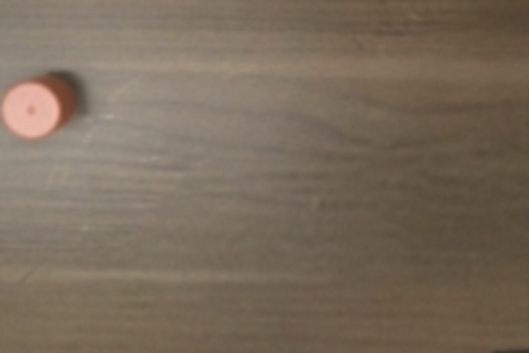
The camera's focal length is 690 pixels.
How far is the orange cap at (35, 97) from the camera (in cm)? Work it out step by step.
True size ≈ 2.6 cm
Opposite edges: (29, 78), (48, 134)
Apparent size = √((48 - 29)² + (134 - 78)²) = 59 px
Depth = focal length · true size / apparent size = 690 · 2.6 / 59 = 30.4 cm
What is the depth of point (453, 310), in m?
0.360
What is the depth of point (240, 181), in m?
0.343
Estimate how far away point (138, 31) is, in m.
0.330
